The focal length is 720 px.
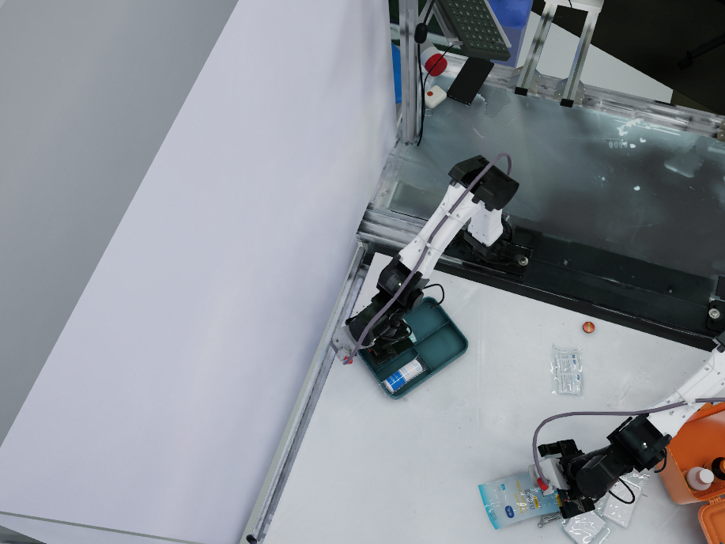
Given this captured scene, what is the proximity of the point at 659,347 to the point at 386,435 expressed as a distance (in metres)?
0.636

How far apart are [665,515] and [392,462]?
56.3 centimetres

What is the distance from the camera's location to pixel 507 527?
1.459m

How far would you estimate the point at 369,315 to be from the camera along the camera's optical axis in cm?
132.4

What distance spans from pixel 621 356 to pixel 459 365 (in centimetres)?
35.6

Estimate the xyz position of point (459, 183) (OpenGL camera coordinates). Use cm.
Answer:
(17.4, 15.7, -127.9)

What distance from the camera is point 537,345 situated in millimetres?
1602

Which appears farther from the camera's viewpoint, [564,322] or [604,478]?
[564,322]

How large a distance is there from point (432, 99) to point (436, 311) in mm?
576

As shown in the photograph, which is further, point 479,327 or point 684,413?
point 479,327

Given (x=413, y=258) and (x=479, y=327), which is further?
(x=479, y=327)

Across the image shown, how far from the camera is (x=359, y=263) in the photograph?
177.7cm

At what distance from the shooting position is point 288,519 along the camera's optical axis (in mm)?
1498

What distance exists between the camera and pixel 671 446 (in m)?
1.494

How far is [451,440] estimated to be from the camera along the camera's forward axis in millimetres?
1535

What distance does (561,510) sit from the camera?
1.327m

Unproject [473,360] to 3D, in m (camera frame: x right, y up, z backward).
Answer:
(0.249, -0.199, -1.599)
